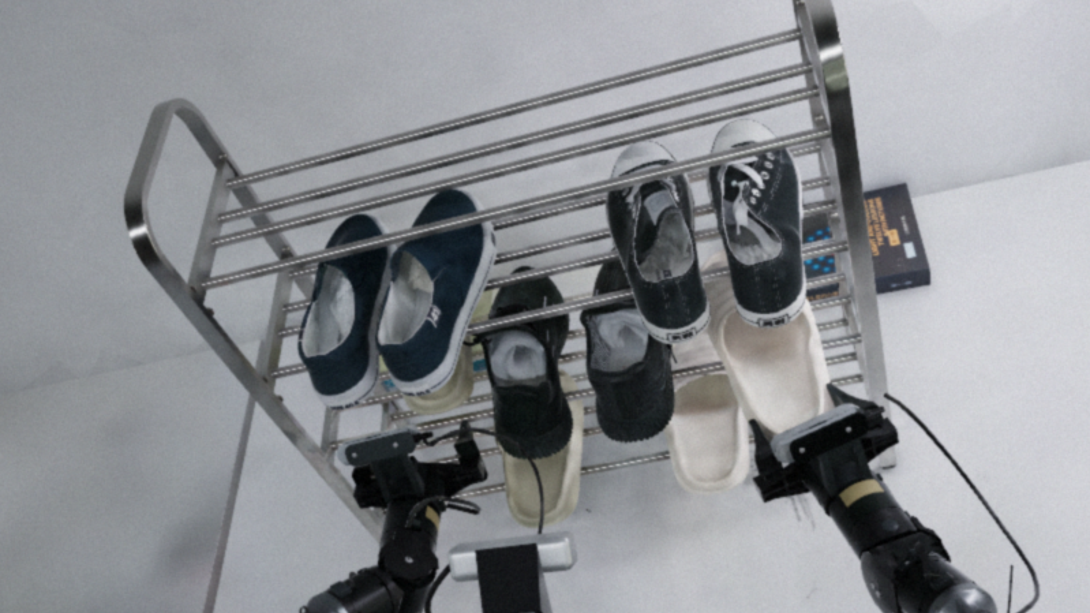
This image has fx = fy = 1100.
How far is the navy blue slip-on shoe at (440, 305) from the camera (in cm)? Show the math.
Actual size ~ 9.3 cm
Opposite edges: (388, 285), (471, 317)
Size in the image = sqrt((471 - 388)**2 + (317 - 285)**2) = 89 px
Depth = focal length * actual size / size in the image = 1100 * 9.3 / 89 = 114.9 cm
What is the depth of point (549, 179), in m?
1.584
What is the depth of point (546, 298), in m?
1.309
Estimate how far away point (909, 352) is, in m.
1.446
